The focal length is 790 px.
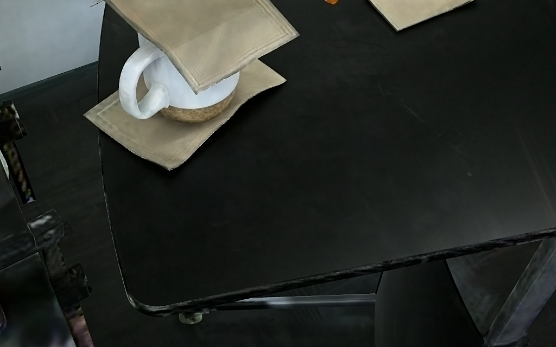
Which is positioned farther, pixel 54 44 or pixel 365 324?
pixel 54 44

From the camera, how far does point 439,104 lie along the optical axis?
29.83 inches

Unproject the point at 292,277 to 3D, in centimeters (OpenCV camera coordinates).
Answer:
(1.2, 8.4, 63.9)

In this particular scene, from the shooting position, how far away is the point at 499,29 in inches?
32.47

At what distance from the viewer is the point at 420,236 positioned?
0.668m

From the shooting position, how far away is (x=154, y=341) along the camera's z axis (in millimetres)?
1649

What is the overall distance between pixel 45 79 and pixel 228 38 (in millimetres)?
1380

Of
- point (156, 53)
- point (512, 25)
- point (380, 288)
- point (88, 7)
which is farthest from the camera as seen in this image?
point (88, 7)

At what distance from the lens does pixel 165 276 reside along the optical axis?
634mm

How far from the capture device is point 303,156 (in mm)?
713

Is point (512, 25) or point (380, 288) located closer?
point (512, 25)

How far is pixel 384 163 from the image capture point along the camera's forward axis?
28.05 inches

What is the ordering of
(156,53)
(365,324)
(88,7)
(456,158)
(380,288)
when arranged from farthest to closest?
1. (88,7)
2. (365,324)
3. (380,288)
4. (456,158)
5. (156,53)

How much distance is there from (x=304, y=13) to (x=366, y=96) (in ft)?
0.420

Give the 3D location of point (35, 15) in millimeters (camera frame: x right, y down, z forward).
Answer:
(-538, -350, 1753)

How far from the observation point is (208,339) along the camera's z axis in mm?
1657

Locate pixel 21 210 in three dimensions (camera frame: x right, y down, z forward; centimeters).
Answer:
(-58.9, 8.6, 181.7)

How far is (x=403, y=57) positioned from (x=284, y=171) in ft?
0.620

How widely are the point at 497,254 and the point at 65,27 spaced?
44.23 inches

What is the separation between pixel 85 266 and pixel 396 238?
1206mm

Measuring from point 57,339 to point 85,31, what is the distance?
1368 millimetres

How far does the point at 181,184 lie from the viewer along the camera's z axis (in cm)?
68.9

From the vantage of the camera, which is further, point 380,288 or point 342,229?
point 380,288
